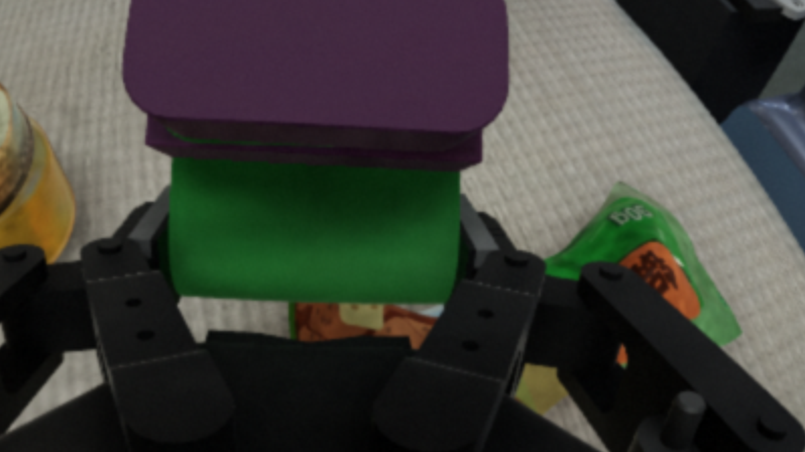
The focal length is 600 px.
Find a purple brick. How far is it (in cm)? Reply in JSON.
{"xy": [406, 77], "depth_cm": 8.8}
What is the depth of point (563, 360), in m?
0.10
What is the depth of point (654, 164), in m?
0.30
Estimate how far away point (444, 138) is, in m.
0.09
